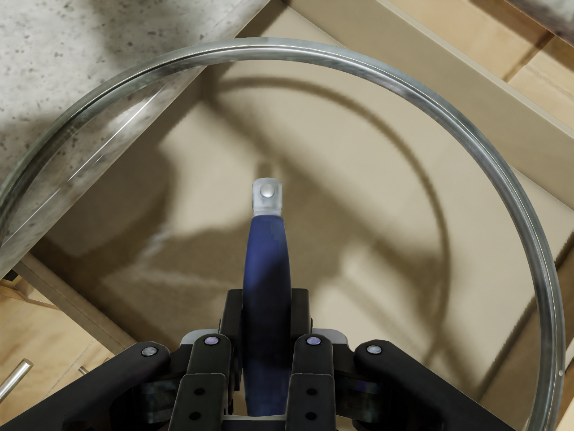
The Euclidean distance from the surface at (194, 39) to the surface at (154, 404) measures 267 millimetres.
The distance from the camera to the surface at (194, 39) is 348 millimetres.
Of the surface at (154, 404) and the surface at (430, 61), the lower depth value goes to the surface at (154, 404).
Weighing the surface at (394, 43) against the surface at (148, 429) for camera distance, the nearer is the surface at (148, 429).
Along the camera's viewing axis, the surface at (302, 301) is 188 millimetres out.
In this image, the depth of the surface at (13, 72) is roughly 330 millimetres.
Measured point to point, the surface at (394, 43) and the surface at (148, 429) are 406 millimetres apart.
